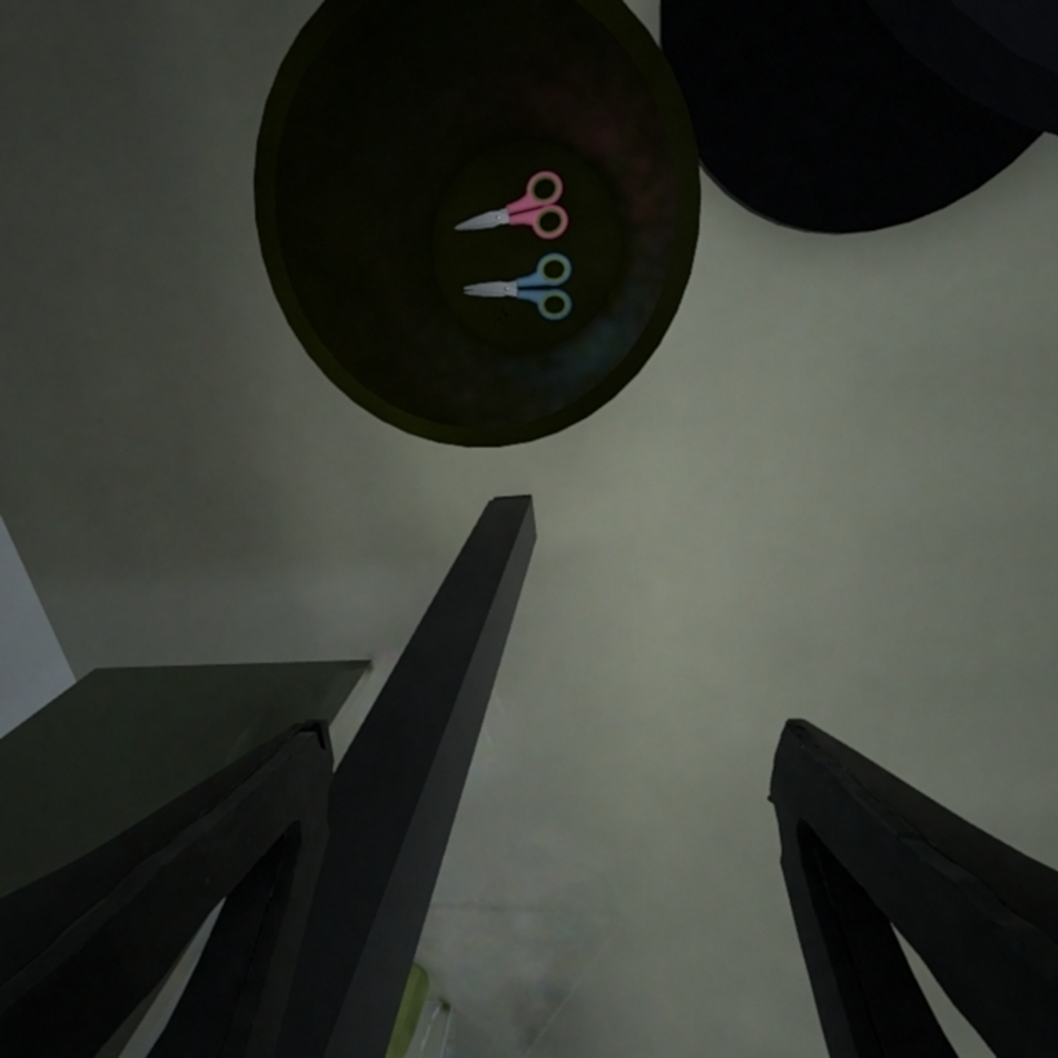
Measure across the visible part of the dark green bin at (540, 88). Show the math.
True size ≈ 29.8 cm
Opposite edges: (256, 223), (699, 223)
Apparent size = 699 - 256 = 443 px
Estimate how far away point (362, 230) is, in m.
0.528
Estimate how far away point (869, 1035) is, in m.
0.068
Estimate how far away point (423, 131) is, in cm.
53.3
